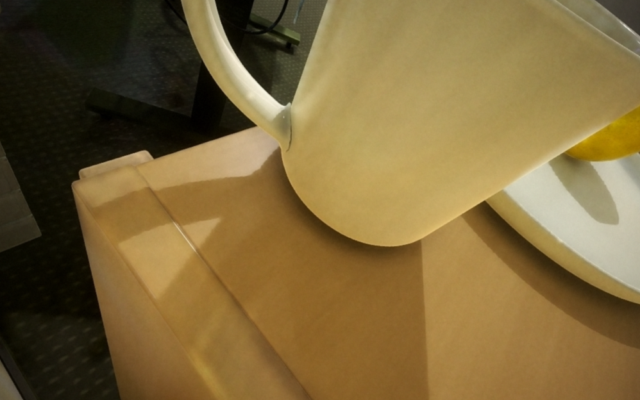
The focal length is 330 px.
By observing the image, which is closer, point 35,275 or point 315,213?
point 315,213

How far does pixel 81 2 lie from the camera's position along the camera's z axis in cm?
120.5

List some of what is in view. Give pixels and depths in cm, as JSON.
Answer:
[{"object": "white mug", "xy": [447, 138], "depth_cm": 8.1}]

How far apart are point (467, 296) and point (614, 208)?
196mm

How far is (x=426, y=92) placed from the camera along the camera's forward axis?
7.6cm

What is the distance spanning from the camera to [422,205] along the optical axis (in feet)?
0.34

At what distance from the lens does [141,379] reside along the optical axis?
0.20 meters

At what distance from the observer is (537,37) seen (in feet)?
0.20

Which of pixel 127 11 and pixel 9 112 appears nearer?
pixel 9 112

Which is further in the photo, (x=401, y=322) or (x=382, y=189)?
(x=401, y=322)

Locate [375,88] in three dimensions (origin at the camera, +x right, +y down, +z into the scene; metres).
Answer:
(0.014, -0.028, 0.083)

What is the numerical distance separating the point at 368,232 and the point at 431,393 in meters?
0.06

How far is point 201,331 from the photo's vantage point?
9.4 centimetres

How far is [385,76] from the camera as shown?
8.0 centimetres

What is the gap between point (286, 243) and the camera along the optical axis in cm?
12.5

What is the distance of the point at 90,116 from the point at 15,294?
0.53 metres

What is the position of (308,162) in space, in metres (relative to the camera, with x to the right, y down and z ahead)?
(-0.004, -0.013, 0.114)

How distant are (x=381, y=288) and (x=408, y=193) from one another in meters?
0.05
